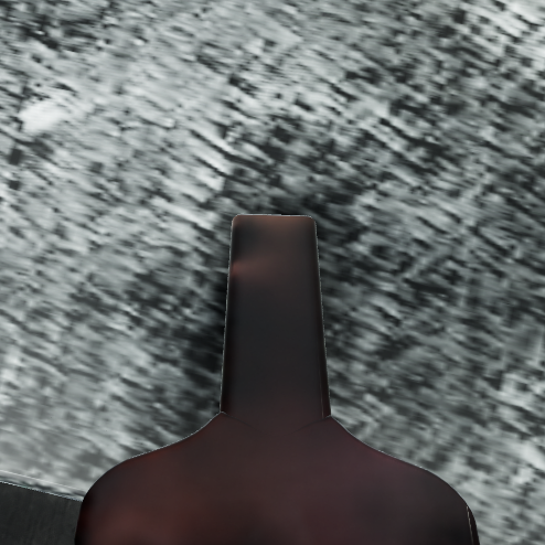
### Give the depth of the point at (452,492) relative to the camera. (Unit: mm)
71 millimeters

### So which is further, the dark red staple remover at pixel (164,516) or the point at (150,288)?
The point at (150,288)

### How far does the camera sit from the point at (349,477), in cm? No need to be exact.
7 centimeters

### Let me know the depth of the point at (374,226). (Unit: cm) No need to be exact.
11 centimeters

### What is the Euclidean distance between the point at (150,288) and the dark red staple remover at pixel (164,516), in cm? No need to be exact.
5 centimeters

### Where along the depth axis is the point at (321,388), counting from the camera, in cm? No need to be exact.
8 centimeters

